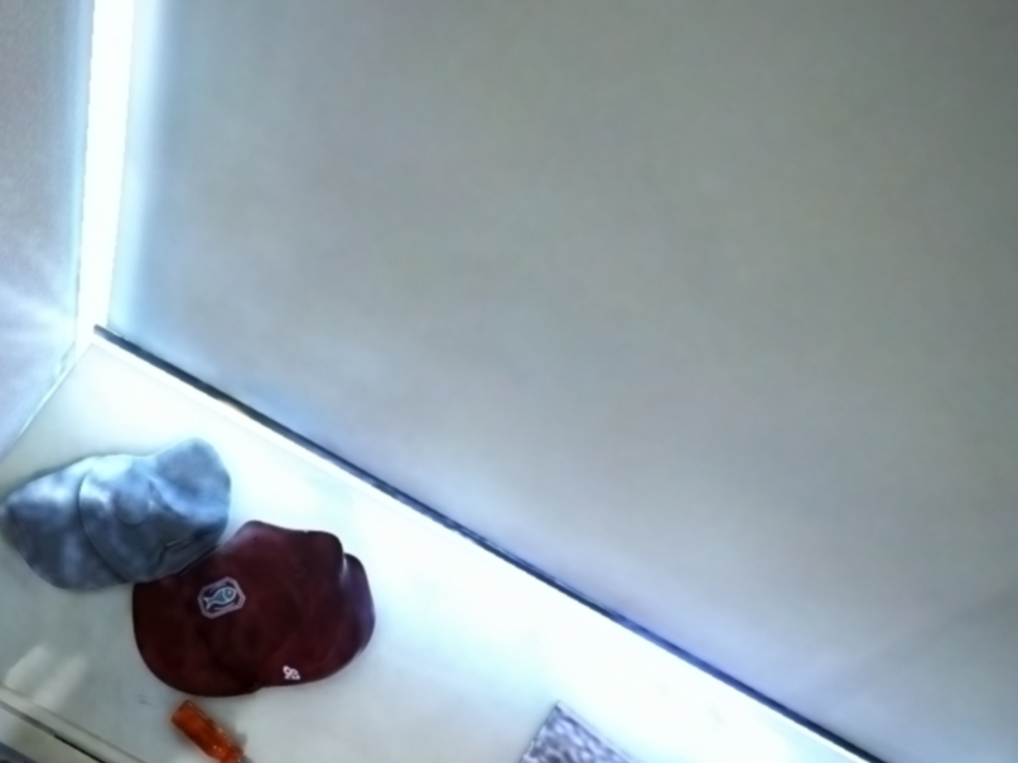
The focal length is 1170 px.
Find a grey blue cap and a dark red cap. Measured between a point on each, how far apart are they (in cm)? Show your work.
Grey blue cap: at (77, 544), depth: about 131.9 cm
Dark red cap: at (187, 618), depth: about 131.3 cm
Gap across the image: about 15.0 cm
Depth gap = 131.9 - 131.3 = 0.6 cm
Total distance = sqrt(gap across the image^2 + depth gap^2) = sqrt(15.0^2 + 0.6^2) = 15.0 cm
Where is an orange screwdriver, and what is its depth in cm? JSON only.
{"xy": [227, 754], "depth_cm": 124.4}
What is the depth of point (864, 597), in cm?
117.6
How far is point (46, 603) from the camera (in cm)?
130.2
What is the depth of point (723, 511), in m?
1.172
